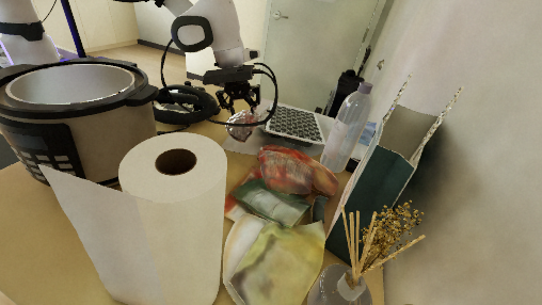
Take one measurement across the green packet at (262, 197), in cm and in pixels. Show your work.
True size ≈ 17.8 cm
Endpoints: (237, 186), (303, 217)
Size in the image = √((303 − 237)² + (217 − 186)²) = 73 px
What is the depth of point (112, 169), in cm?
47.3
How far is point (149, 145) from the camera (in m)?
0.240
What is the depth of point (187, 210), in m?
0.197
